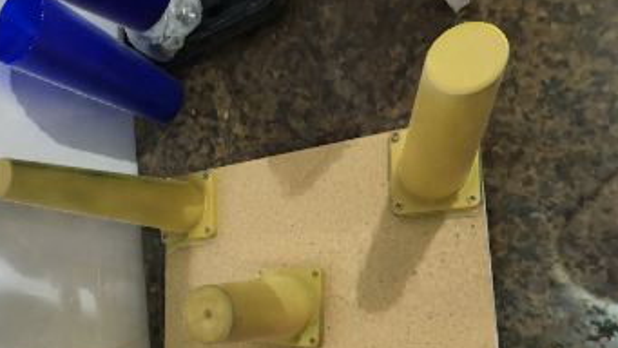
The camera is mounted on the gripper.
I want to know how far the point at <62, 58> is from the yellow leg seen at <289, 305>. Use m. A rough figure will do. around 0.26 m
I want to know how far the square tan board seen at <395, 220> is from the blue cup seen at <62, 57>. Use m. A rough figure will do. around 0.28 m
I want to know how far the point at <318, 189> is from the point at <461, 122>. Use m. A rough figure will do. around 0.18 m
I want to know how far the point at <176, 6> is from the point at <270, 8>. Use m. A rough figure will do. around 0.09 m
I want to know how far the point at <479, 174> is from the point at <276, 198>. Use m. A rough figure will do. around 0.16 m
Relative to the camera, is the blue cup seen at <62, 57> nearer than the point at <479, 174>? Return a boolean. false
